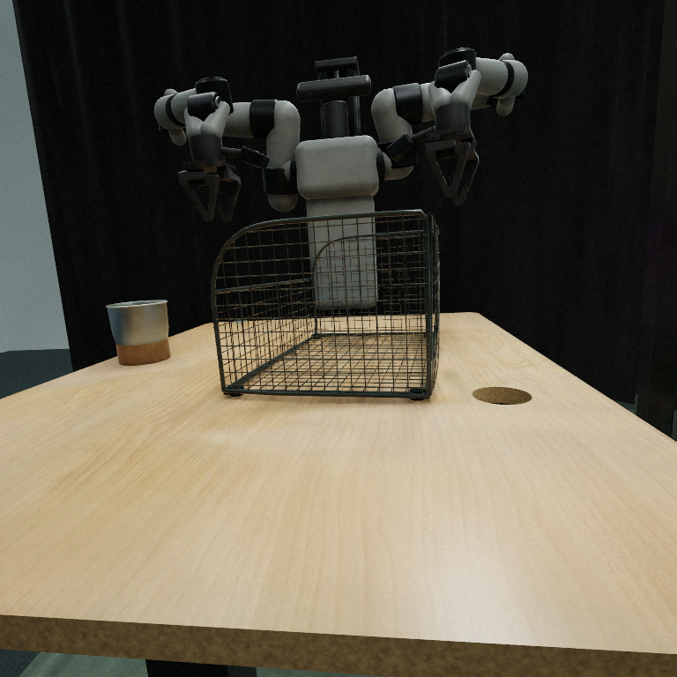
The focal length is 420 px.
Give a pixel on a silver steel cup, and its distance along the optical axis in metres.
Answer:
(142, 319), 0.569 metres

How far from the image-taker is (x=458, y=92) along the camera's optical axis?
0.680m

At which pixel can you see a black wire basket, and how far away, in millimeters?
(428, 222), 344 millimeters

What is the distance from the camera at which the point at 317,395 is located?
39.0 cm

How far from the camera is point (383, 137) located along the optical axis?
1.022 meters

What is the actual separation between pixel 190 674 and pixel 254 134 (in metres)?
1.069

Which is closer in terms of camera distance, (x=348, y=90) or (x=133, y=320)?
(x=133, y=320)

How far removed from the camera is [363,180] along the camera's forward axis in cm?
100.4

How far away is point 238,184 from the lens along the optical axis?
83.1 cm

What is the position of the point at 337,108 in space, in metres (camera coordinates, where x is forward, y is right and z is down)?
(1.024, -0.003, -0.553)

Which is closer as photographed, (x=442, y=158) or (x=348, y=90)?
(x=442, y=158)

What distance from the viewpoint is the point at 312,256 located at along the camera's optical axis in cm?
108.5

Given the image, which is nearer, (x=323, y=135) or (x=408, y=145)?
(x=408, y=145)

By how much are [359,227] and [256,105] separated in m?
0.378

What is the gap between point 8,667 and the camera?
2.603ft

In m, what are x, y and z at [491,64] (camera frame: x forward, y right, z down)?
(0.793, 0.286, -0.511)

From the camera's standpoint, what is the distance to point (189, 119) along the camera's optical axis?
0.767m

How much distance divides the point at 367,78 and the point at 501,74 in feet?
1.066

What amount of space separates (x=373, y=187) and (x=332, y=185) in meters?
0.097
